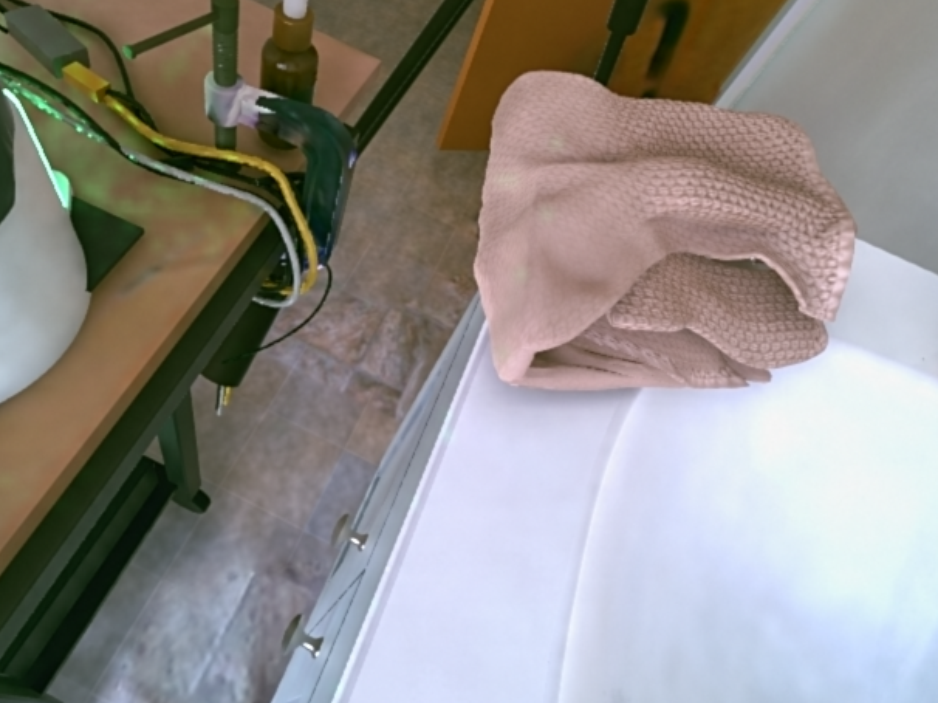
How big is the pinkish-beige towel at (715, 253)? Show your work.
True size ≈ 19.0 cm
Edges: (478, 220), (849, 272)
Size in the image = sqrt((849 - 478)^2 + (272 - 220)^2) = 375 px
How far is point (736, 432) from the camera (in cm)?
37.3
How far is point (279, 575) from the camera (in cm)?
102.2
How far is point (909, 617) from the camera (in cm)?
37.9
